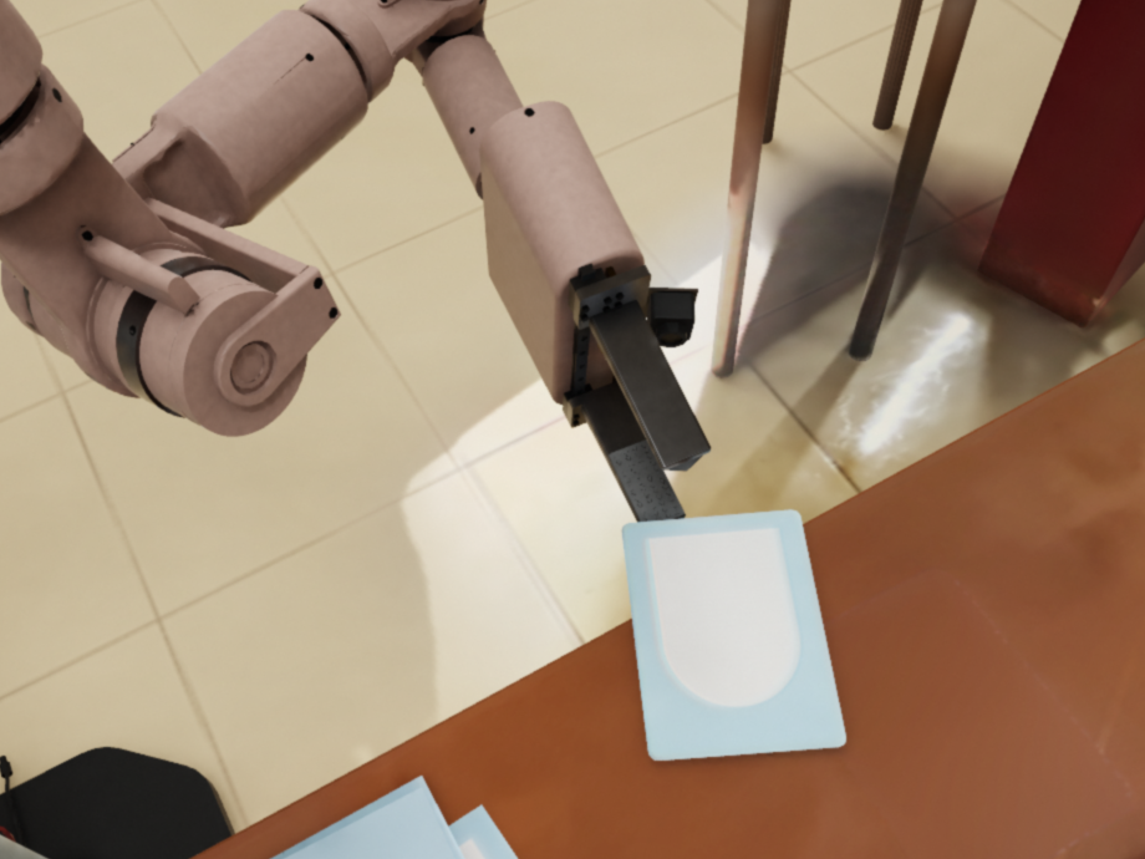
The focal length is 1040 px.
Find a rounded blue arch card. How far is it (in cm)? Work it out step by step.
Pixel: (762, 655)
Opposite edges: (636, 646), (822, 624)
Apparent span = √((822 − 636)² + (646 − 624)²) = 187 px
True span ≈ 9.7 cm
Distance from the camera = focal length × true span ÷ apparent span = 1040 × 9.7 ÷ 187 = 53.9 cm
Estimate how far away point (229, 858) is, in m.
0.49
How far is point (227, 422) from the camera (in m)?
0.45
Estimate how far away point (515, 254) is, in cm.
55.5
